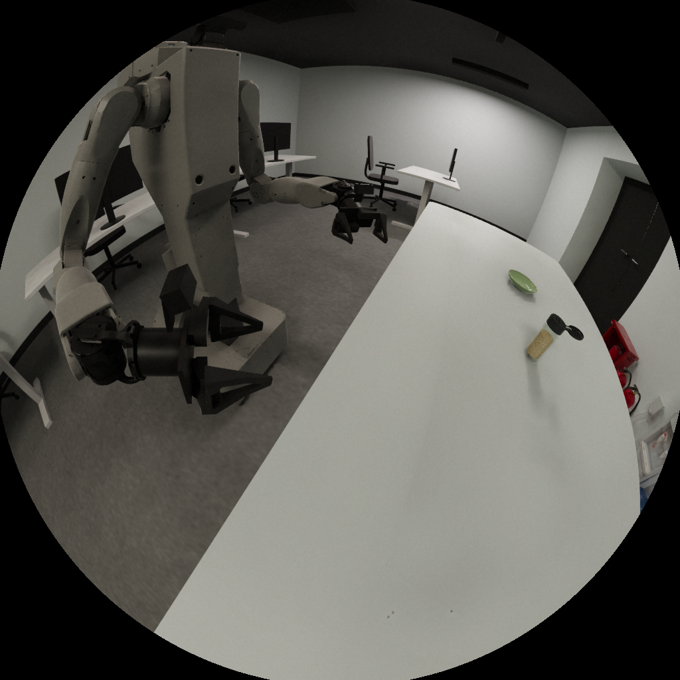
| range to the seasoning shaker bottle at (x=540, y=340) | 12.2 inches. |
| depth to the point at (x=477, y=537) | 6.5 inches. |
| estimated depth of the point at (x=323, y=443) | 9.3 inches. |
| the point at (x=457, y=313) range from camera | 15.8 inches. |
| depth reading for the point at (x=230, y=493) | 30.9 inches. |
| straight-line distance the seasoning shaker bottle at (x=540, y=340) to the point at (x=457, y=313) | 6.5 inches. |
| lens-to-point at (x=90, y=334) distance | 6.1 inches. |
